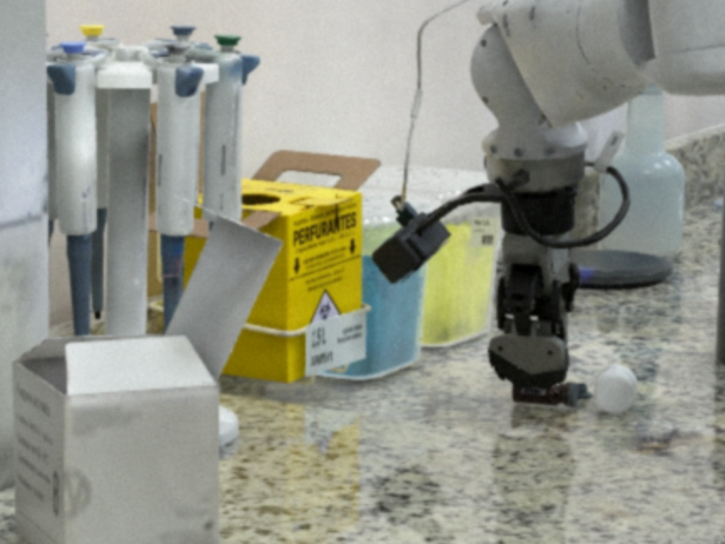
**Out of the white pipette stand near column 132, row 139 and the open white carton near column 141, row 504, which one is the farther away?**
the white pipette stand

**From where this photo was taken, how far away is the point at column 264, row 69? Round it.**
8 feet

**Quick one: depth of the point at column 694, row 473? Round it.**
7 feet

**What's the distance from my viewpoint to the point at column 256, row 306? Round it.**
8 feet

